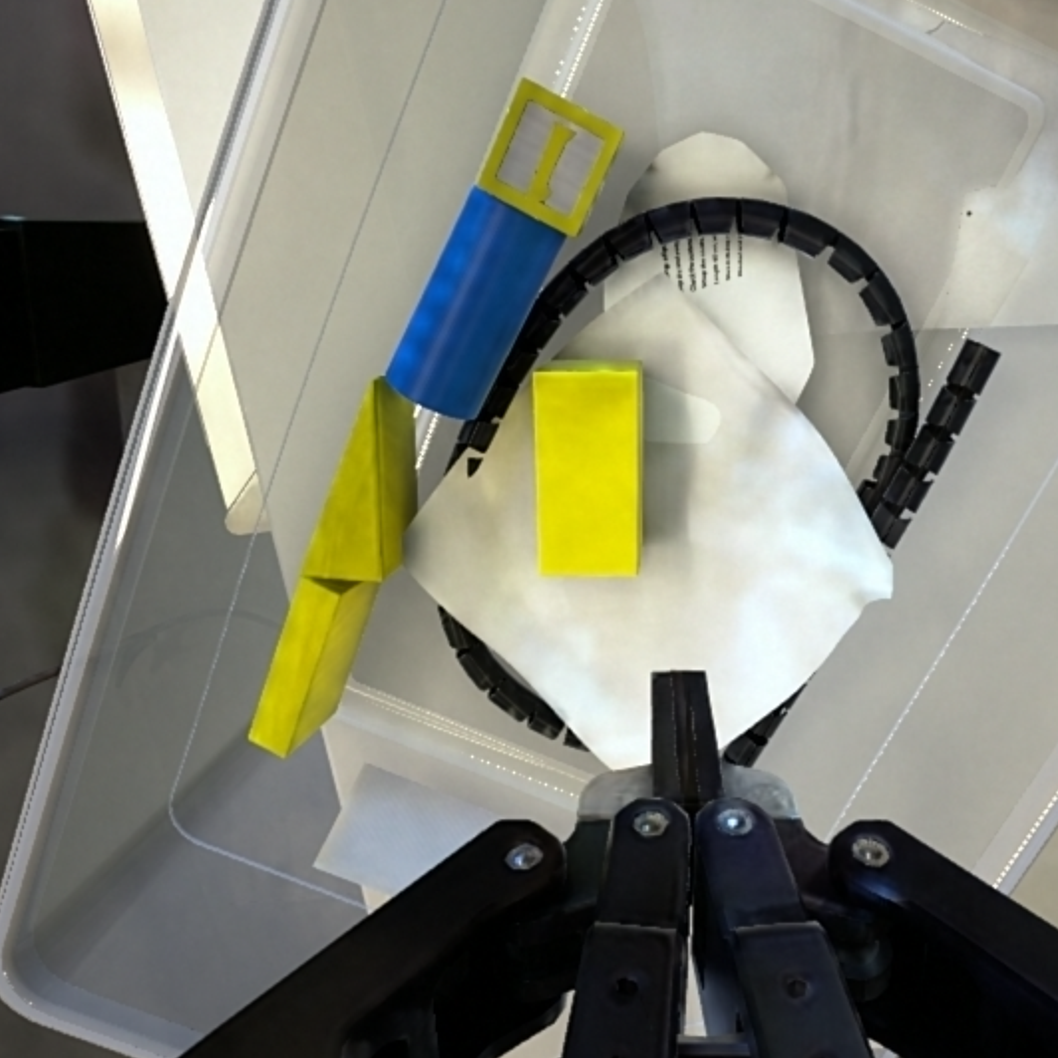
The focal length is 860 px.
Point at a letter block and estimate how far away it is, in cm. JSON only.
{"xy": [531, 144], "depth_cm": 22.0}
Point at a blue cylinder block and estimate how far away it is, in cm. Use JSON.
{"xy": [462, 333], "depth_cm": 23.2}
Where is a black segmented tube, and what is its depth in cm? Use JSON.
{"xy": [516, 368], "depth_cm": 25.5}
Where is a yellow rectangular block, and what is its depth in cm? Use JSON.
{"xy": [315, 697], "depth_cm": 26.9}
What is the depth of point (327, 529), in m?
0.250
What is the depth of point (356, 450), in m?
0.244
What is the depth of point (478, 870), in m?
0.117
